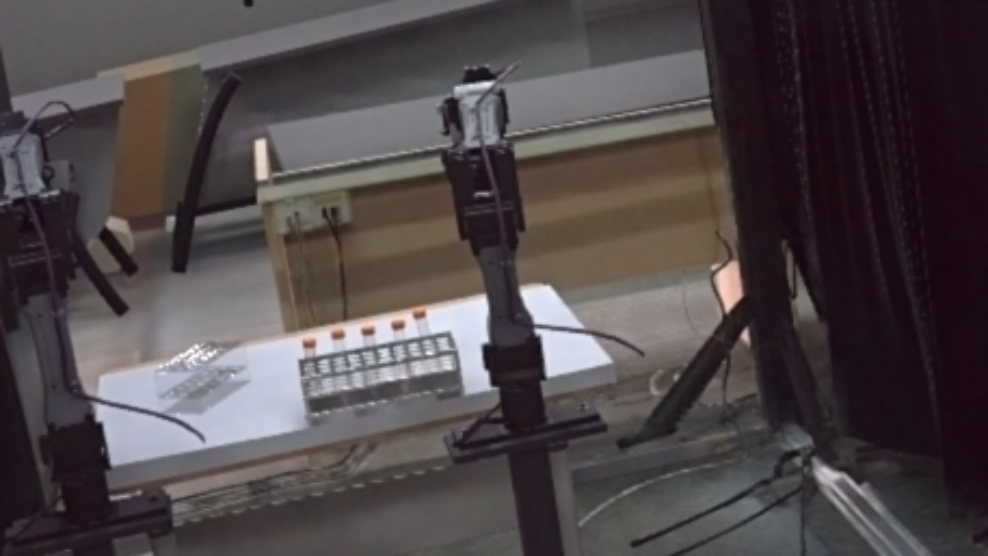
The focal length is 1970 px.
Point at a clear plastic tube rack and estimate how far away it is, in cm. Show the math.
Location: (176, 396)
Endpoints: (158, 405), (246, 351)
Apparent size = √((246 - 158)² + (405 - 351)²) = 103 px
Real size ≈ 17.6 cm
Depth = focal length · real size / apparent size = 1970 · 17.6 / 103 = 336.6 cm
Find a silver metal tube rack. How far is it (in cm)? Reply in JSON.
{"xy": [426, 388], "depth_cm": 305.5}
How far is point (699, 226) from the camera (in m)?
4.83
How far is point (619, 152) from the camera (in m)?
4.76
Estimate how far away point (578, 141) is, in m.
4.68
